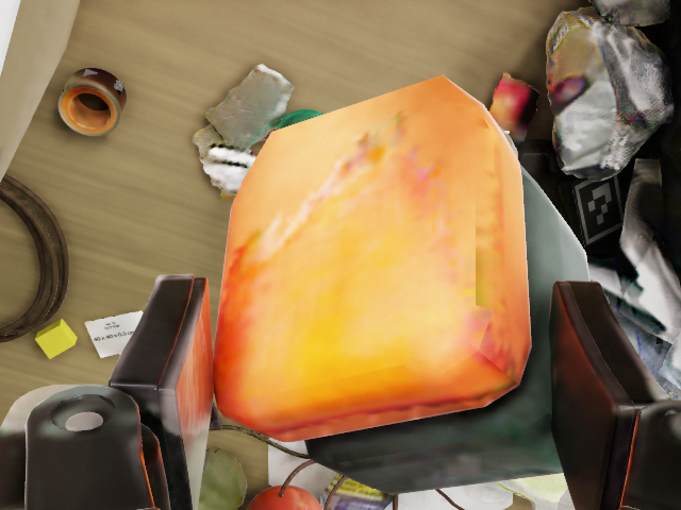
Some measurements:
- Guess how far the coiled cable at pixel column 27, row 218 is from the lens. (in millimeters) Digits only.
= 724
- Guess how far the hollow cylinder at pixel column 68, row 101 is from the lens. (in millimeters) Digits only.
= 635
- Guess how far the crumpled grey wrapper at pixel column 252, row 115 is from the lens. (in millimeters) Digits only.
= 660
- Guess how far the orange block at pixel column 344, row 323 is from the lens. (in millimeters) Digits only.
= 136
- Guess how far the crumpled bag at pixel column 593, row 142 is from the lens. (in millimeters) Digits only.
= 622
- Guess how far the point at column 565, row 202 is from the lens. (in millimeters) Digits only.
= 683
- Is distance camera to the marker tile at pixel column 595, row 225 smaller than 380 millimeters? True or false?
= False
